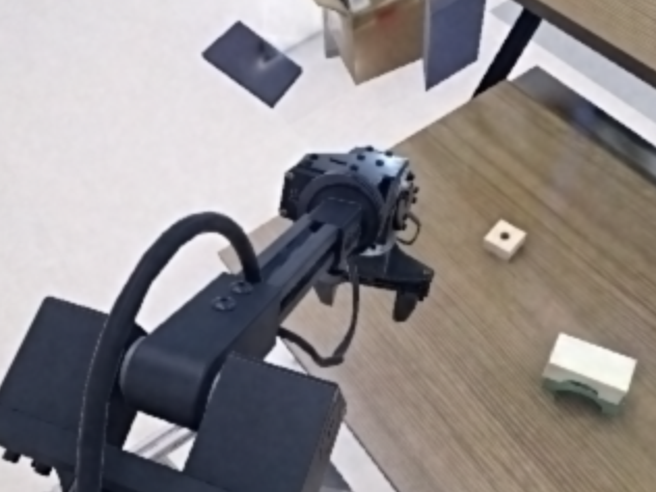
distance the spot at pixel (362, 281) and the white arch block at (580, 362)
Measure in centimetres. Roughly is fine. 19
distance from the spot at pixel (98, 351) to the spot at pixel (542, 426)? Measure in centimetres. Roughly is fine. 50
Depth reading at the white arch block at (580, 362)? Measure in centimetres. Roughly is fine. 54
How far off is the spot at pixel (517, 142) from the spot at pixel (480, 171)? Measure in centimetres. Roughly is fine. 6
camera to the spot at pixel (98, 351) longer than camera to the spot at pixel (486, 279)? no
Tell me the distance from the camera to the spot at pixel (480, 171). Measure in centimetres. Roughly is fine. 74
